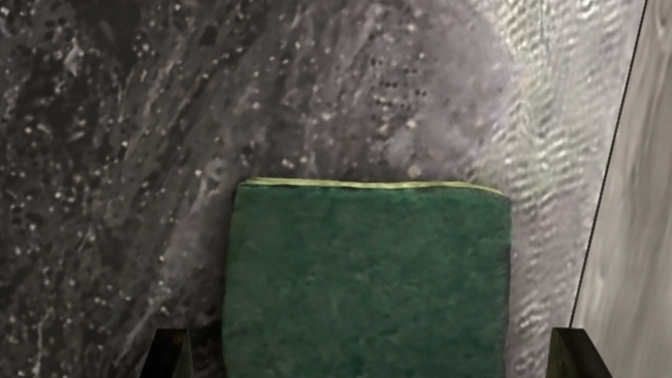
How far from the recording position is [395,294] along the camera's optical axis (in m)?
0.176

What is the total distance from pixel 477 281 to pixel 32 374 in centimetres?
12.1

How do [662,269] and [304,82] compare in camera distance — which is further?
[662,269]

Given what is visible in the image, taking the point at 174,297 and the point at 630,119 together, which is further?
the point at 630,119

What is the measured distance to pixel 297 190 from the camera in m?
0.179

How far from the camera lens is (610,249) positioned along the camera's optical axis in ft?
3.527

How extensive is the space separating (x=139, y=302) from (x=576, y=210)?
12.0 cm

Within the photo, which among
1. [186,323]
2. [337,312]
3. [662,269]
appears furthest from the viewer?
[662,269]

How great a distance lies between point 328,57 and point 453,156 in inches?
1.70

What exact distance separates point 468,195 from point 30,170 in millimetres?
117

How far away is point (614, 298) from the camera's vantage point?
3.521 feet

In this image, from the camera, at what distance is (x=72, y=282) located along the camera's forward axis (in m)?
0.198

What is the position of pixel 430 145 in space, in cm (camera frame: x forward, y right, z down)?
(20.0, 2.6, -1.2)

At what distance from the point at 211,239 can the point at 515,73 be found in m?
0.094

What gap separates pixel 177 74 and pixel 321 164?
0.046m

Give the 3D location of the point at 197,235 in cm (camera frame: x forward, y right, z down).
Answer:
(19.9, -3.7, 1.3)

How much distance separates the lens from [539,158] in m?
0.200

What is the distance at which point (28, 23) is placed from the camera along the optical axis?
7.87 inches

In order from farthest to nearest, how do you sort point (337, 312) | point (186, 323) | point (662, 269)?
point (662, 269), point (186, 323), point (337, 312)

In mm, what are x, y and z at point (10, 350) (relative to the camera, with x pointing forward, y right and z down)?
(198, -88, 44)

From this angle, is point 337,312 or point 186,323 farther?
point 186,323

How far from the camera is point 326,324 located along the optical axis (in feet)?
0.582

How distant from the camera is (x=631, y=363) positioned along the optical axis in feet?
3.513
